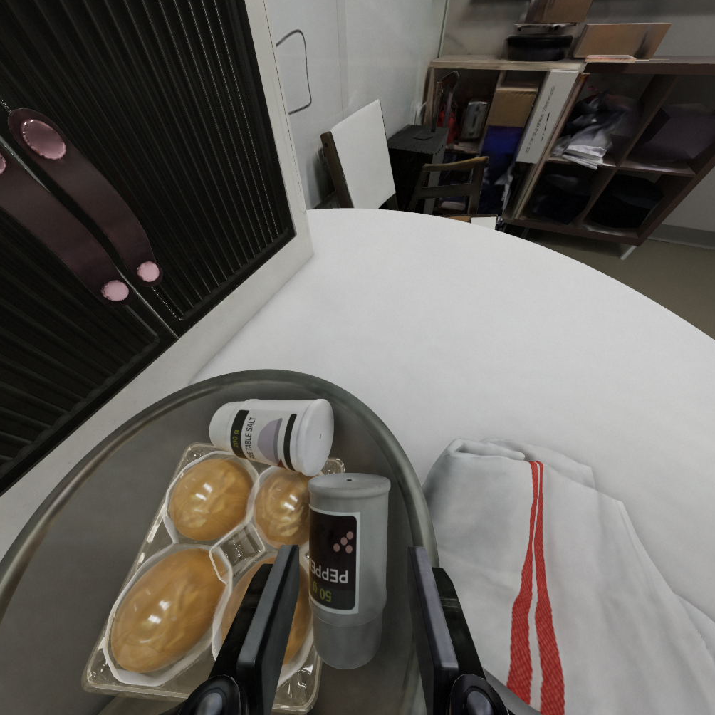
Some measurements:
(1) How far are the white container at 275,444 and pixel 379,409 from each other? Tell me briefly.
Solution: They're about 12.3 cm apart.
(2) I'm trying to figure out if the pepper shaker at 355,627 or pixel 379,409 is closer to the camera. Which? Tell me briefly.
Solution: The pepper shaker at 355,627.
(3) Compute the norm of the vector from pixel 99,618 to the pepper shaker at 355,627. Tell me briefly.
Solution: Straight line: 14.0 cm.
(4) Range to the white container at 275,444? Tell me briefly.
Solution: The camera is 13.3 cm from the white container at 275,444.
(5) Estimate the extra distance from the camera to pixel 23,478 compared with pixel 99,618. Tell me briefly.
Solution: Pixel 23,478 sits 3.4 cm further back.
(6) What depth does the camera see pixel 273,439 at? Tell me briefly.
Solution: Somewhere near 13.4 cm.
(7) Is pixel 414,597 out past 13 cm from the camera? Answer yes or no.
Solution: No.
